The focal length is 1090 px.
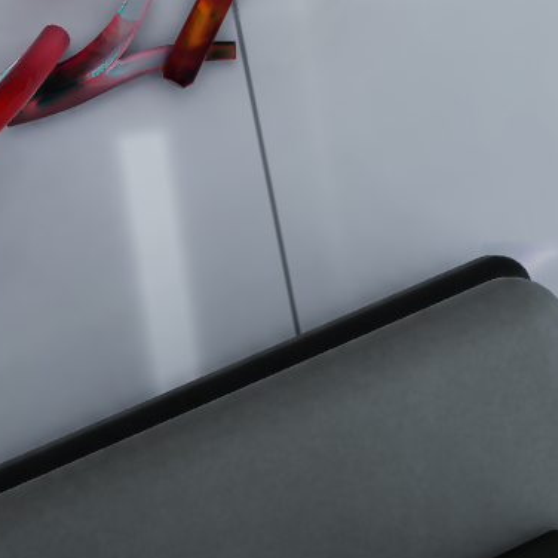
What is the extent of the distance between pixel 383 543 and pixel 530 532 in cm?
9.9

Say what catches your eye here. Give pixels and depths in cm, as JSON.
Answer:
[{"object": "red handled pliers", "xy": [106, 74], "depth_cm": 85.1}]

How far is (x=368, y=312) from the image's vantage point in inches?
31.92

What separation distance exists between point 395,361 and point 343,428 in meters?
0.055

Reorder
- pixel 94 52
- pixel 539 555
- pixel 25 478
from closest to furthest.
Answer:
pixel 539 555 < pixel 25 478 < pixel 94 52

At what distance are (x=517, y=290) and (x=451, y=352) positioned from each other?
65 mm

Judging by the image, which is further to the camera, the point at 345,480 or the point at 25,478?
the point at 25,478

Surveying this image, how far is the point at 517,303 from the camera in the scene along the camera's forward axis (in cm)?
72.7

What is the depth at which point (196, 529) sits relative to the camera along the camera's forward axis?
69.9 cm

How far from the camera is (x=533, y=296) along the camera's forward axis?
731mm

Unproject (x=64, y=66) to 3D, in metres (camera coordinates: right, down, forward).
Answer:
(-0.165, -0.164, 0.837)

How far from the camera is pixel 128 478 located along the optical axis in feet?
2.299

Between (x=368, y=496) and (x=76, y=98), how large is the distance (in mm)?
382

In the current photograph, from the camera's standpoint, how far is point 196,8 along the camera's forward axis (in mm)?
851

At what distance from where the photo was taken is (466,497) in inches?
28.28

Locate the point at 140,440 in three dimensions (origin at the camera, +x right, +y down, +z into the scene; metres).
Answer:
(-0.091, 0.105, 0.724)

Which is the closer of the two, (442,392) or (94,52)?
(442,392)

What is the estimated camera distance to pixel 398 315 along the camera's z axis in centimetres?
80.0
